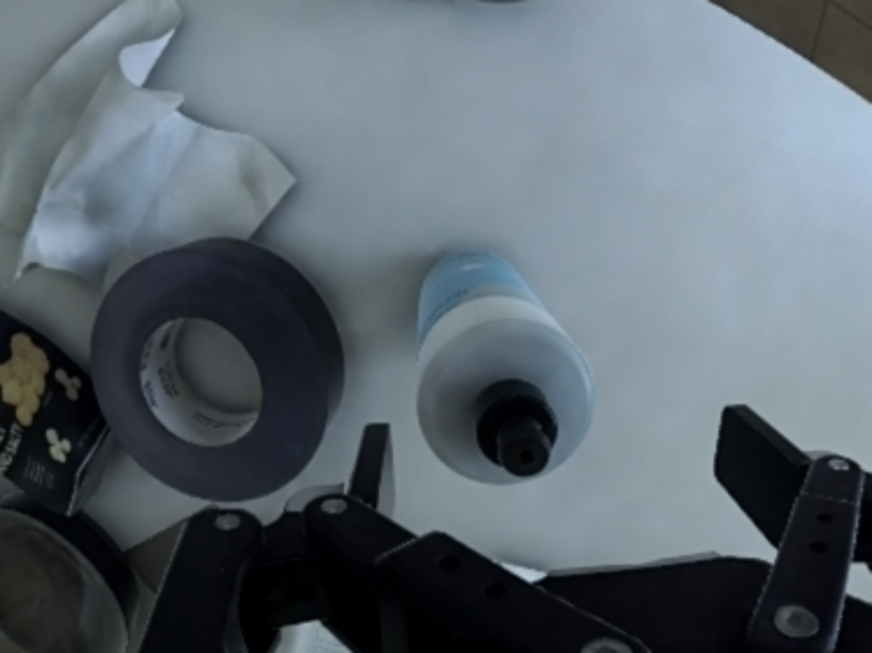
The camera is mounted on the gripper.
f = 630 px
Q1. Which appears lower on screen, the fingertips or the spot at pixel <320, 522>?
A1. The spot at pixel <320, 522> is lower in the image.

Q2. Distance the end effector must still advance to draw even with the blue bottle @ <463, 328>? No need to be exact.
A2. Still 5 cm.

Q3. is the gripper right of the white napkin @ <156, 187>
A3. yes

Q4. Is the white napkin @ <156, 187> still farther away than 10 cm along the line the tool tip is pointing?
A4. yes

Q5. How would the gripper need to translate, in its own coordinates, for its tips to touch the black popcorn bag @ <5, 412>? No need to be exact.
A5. Estimate: 31 cm to the left, 7 cm down and 16 cm forward.

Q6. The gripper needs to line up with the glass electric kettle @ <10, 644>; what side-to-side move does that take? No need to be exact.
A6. That's 29 cm to the left.

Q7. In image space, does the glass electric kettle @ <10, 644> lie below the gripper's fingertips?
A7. Yes.

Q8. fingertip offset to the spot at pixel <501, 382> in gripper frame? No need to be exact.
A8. That's 1 cm to the left, 0 cm up and 4 cm forward.

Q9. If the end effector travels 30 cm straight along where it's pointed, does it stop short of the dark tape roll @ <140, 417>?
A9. no

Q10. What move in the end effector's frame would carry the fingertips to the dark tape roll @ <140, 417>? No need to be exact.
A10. In the end effector's own frame, reaching the dark tape roll @ <140, 417> takes a move of 21 cm to the left, 7 cm down and 17 cm forward.

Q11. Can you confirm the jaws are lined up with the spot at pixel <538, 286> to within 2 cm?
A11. no

